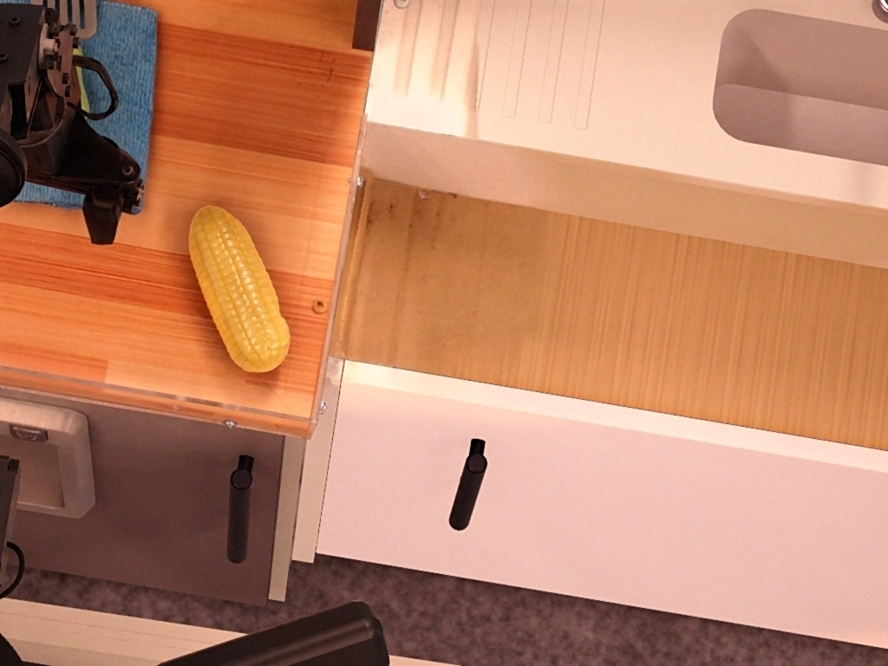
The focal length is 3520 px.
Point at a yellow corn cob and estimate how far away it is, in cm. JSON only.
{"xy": [233, 294], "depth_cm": 173.0}
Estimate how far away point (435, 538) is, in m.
2.165
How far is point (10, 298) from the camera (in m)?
1.756
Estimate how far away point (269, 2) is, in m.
1.813
